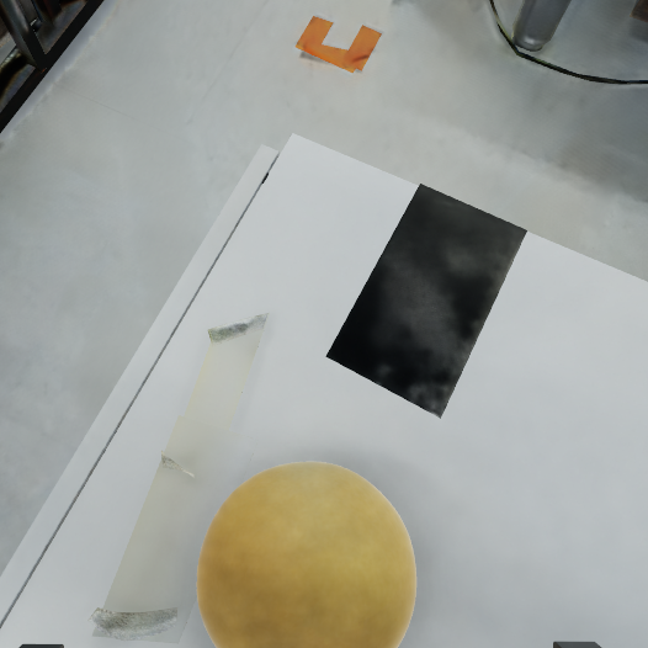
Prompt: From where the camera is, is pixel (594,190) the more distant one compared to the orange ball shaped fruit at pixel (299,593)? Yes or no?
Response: yes

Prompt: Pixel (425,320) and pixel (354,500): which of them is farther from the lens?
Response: pixel (425,320)

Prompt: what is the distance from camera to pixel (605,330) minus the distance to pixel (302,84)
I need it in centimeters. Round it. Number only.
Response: -104

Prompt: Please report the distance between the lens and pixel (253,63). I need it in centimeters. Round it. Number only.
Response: 131

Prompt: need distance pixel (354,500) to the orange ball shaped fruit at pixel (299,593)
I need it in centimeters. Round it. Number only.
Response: 3

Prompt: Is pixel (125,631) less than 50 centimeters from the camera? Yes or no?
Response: yes

